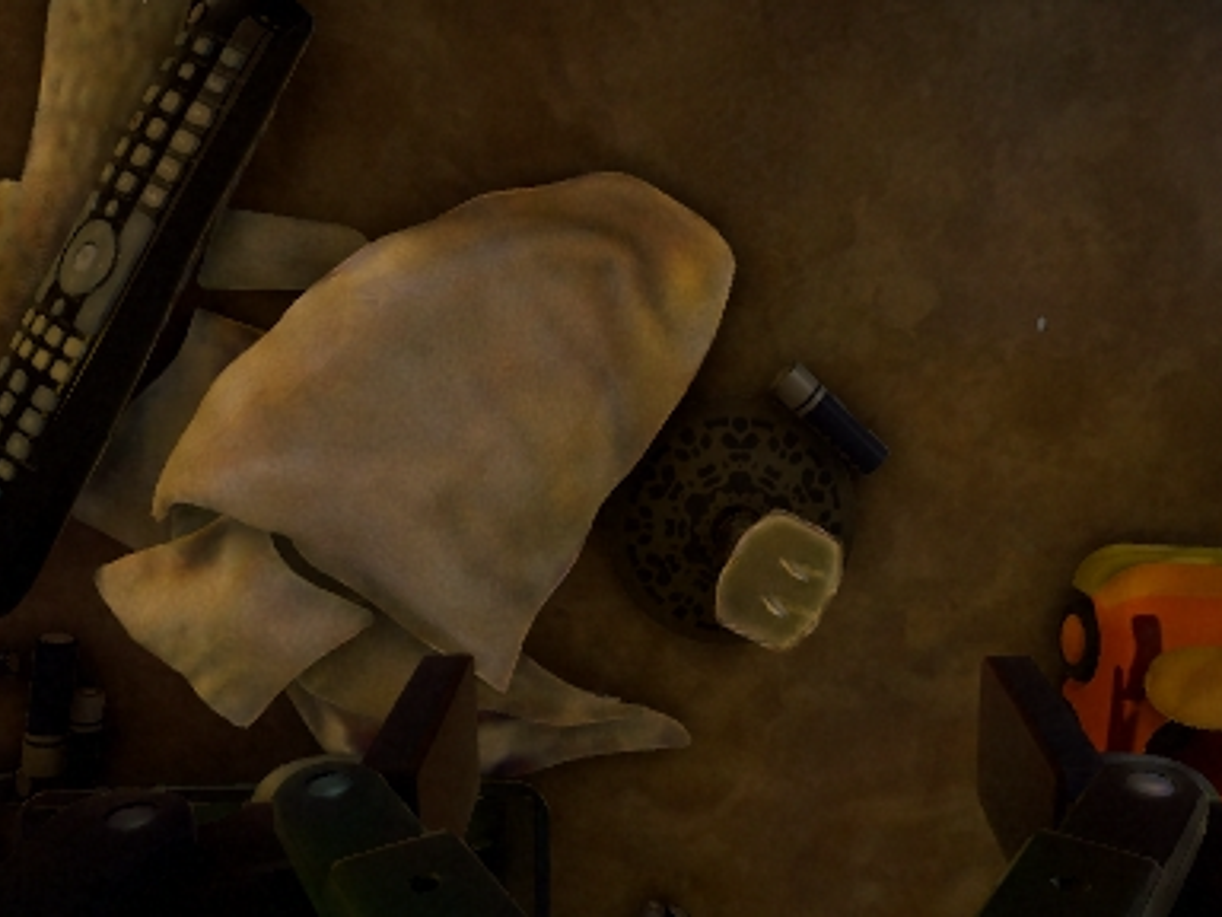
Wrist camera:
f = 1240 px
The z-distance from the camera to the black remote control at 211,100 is 15 in.
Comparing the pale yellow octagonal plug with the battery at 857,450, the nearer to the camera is the pale yellow octagonal plug.
